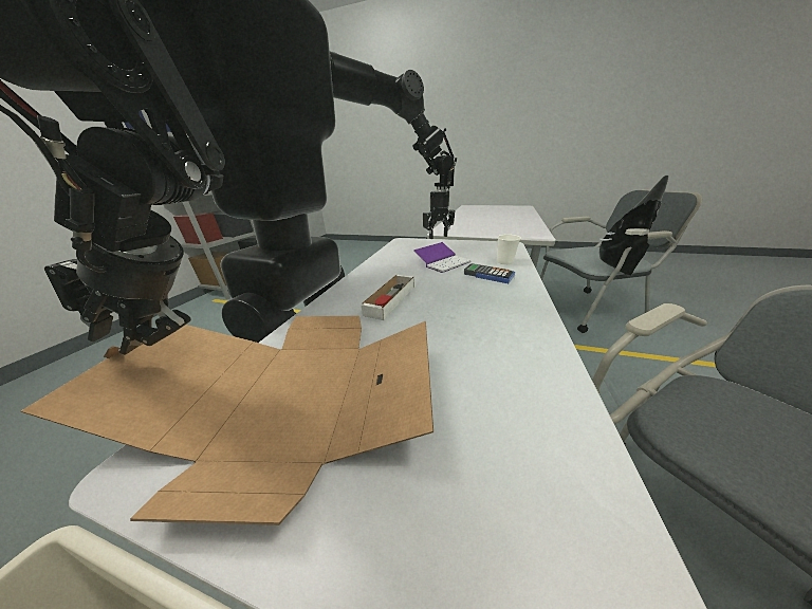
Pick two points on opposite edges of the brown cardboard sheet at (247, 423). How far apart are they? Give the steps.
Real span ≈ 38.6 cm
Endpoints: (95, 435), (432, 409)
Span in pixels = sqrt((432 - 95)^2 + (435 - 409)^2) = 338 px
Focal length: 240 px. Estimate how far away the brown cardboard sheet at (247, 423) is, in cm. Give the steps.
Depth = focal length * real span / span in pixels = 240 * 38.6 / 338 = 27.4 cm
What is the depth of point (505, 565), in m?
0.203
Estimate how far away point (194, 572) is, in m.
0.206
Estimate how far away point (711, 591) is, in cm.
66.4
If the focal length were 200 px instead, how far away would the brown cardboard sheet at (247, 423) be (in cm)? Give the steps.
Depth = focal length * real span / span in pixels = 200 * 38.6 / 338 = 22.8 cm
